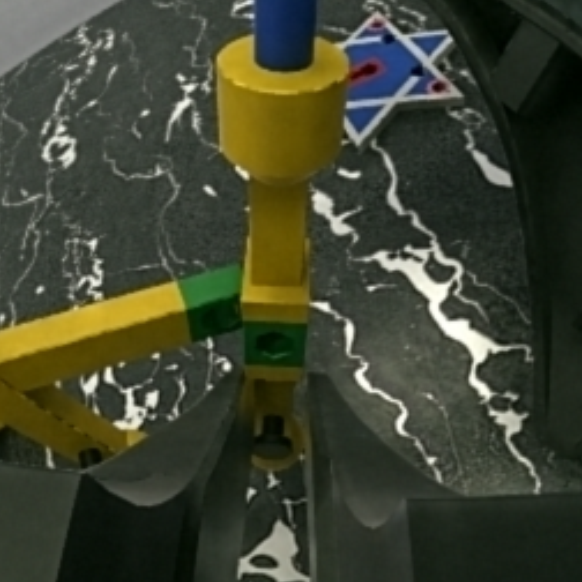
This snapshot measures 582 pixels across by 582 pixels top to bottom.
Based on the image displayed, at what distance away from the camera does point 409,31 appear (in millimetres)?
311

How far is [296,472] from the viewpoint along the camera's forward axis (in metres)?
0.20

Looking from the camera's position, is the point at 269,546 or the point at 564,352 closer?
the point at 564,352

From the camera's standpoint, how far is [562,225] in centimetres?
12.1

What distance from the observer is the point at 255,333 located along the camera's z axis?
0.12m

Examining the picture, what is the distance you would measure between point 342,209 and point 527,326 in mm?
95

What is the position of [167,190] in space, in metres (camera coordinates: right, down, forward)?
(-0.063, -0.051, 0.302)

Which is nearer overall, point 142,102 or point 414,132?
point 414,132

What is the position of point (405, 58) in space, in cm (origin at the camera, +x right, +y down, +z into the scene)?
(5.8, -11.8, 28.9)

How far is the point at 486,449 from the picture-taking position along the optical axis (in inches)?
7.28

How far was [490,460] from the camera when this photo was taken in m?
0.18

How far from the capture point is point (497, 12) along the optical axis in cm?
11.9

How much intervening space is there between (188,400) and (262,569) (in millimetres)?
74

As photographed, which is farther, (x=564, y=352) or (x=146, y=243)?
(x=146, y=243)

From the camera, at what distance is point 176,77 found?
359mm

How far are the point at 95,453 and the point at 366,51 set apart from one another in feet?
0.81

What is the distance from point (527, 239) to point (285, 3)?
0.07 meters

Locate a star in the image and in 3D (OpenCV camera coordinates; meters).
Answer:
(403, 54), at (0.057, -0.122, 0.291)
